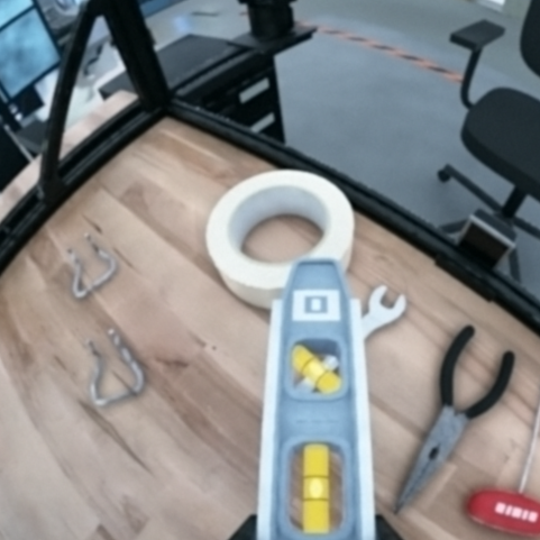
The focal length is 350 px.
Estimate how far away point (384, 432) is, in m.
0.240
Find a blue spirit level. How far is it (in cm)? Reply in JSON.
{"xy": [314, 319], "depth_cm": 16.4}
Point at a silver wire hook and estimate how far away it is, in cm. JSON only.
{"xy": [103, 401], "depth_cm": 24.8}
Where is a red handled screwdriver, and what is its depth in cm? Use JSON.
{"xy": [528, 512], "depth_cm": 19.7}
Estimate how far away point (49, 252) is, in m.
0.317
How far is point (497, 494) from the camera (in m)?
0.206
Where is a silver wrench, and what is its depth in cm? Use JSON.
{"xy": [368, 322], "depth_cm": 26.5}
